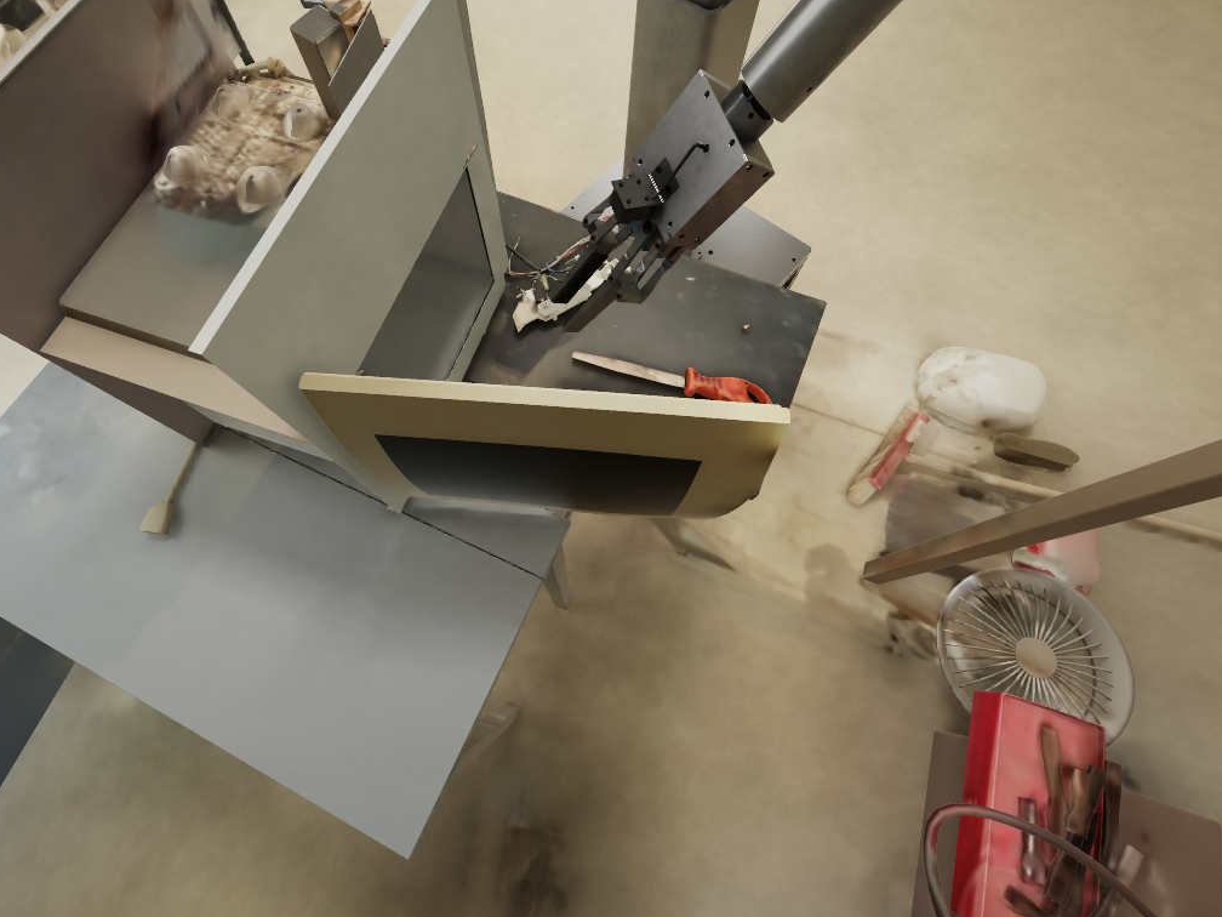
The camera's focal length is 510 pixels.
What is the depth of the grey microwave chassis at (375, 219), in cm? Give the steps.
True span ≈ 36.4 cm
Edge pixels: (255, 435), (472, 46)
Span in pixels = sqrt((472 - 255)^2 + (435 - 46)^2) = 445 px
Distance from the camera = focal length * true span / span in pixels = 510 * 36.4 / 445 = 41.7 cm
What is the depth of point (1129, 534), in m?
1.344
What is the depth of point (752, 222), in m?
1.298
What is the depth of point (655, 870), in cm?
114.3
